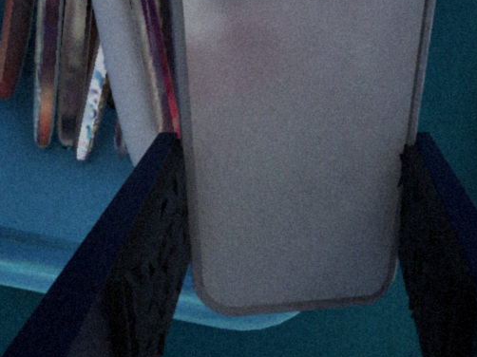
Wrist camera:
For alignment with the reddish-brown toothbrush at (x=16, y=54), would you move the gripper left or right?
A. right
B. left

B. left

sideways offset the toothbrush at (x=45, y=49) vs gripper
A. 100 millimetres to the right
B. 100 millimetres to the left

B. 100 millimetres to the left

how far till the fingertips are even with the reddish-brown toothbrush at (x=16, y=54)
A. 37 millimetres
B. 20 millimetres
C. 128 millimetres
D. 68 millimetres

C. 128 millimetres

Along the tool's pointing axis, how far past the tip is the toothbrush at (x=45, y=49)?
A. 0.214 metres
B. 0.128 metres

B. 0.128 metres

